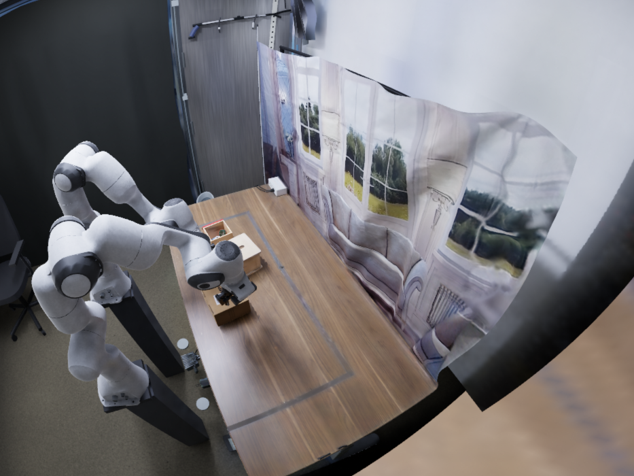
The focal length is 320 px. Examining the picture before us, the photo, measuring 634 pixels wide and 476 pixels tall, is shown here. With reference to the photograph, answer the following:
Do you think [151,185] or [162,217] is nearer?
[162,217]

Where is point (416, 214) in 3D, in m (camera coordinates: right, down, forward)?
(0.313, -0.073, 0.958)

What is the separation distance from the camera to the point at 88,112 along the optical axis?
6.318ft

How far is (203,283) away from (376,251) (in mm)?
677

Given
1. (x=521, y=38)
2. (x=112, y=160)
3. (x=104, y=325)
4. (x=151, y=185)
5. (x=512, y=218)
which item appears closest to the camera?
(x=512, y=218)

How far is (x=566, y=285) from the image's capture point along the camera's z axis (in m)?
1.08

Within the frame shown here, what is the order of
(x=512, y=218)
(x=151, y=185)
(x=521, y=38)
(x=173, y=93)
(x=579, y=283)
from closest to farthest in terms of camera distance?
(x=512, y=218) → (x=521, y=38) → (x=579, y=283) → (x=173, y=93) → (x=151, y=185)

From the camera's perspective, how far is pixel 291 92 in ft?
4.45

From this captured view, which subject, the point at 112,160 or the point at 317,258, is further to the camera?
the point at 317,258

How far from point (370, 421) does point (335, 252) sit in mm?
826

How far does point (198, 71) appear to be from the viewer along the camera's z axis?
2241mm

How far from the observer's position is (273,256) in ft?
4.86

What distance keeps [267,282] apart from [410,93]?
4.296 ft

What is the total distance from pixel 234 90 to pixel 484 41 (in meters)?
2.11

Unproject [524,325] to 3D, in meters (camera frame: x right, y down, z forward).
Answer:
(1.064, 0.453, 1.335)

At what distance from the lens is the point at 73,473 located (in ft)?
3.80

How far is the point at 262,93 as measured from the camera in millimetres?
1698

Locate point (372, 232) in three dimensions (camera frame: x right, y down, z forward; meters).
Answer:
(0.204, -0.021, 1.156)

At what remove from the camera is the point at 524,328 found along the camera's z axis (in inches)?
52.64

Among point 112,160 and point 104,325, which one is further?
point 112,160

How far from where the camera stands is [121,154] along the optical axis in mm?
2285

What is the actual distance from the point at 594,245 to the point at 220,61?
2812 millimetres

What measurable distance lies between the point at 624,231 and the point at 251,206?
181.8cm
